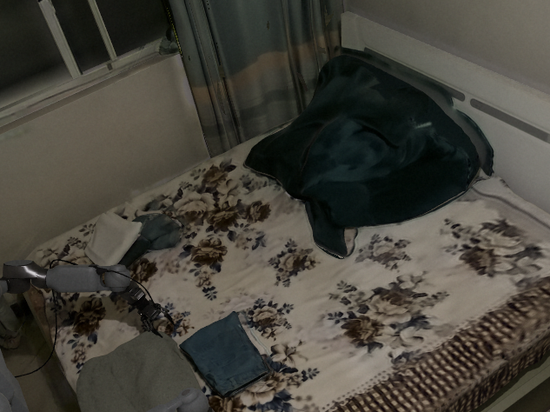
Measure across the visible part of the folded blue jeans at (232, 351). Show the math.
True span: about 22.6 cm
Opposite edges: (199, 372), (251, 341)
Span in the image = sqrt((251 - 199)^2 + (372 - 341)^2) = 61 px
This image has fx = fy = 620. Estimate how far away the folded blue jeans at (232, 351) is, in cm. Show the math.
Depth = focal length * true span / span in the image = 620 * 22.6 / 61 = 229.7 cm
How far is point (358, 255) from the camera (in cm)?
268.5
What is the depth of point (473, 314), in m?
2.36
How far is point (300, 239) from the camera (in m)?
2.79
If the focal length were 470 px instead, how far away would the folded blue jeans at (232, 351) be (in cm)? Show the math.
Depth = focal length * true span / span in the image = 470 * 22.6 / 61 = 174.1 cm
